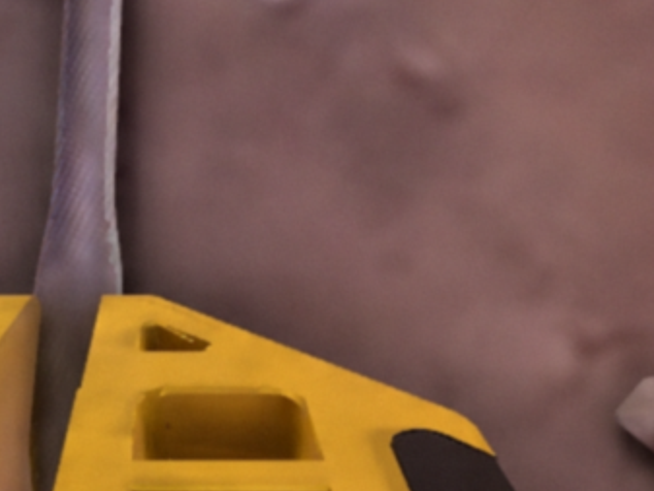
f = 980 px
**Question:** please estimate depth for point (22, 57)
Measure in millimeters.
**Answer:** 101 millimeters

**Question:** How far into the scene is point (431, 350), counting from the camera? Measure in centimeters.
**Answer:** 10.1 centimeters

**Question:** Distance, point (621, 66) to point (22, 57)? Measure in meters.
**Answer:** 0.066 meters

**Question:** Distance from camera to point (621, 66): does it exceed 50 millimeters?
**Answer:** yes

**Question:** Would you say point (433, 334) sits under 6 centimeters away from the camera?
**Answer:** no

